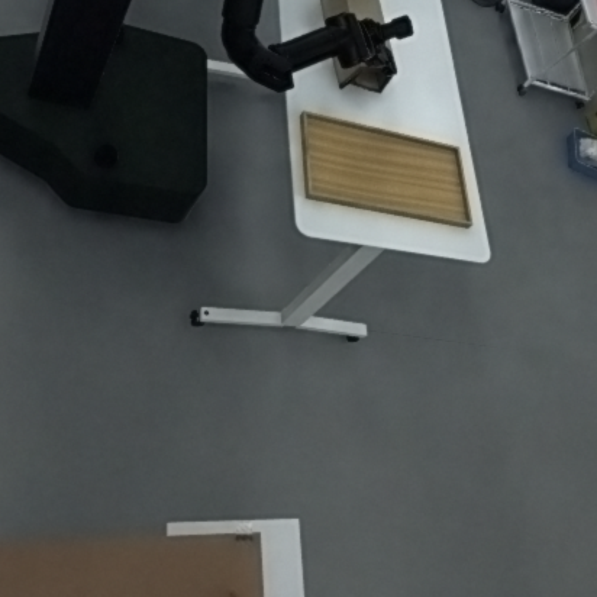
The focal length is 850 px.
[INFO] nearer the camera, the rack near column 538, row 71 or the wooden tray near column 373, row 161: The wooden tray
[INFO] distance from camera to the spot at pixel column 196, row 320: 272 cm
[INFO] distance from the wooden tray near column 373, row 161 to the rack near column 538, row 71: 211 cm
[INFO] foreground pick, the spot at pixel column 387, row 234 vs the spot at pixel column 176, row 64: The spot at pixel column 387, row 234
